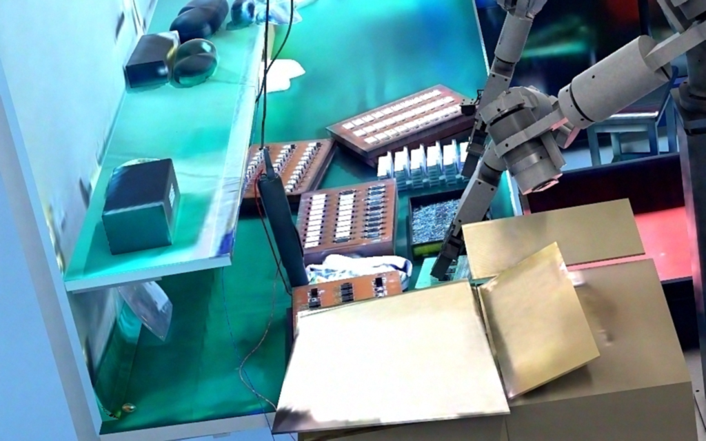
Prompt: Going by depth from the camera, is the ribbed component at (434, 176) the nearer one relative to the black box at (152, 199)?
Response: Nope

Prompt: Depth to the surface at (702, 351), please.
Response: 3.08 meters

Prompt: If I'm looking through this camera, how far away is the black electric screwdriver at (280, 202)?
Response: 2.99 meters

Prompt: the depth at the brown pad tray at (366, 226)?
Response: 3.22 meters

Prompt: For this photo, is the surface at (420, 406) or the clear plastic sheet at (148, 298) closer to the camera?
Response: The surface at (420, 406)

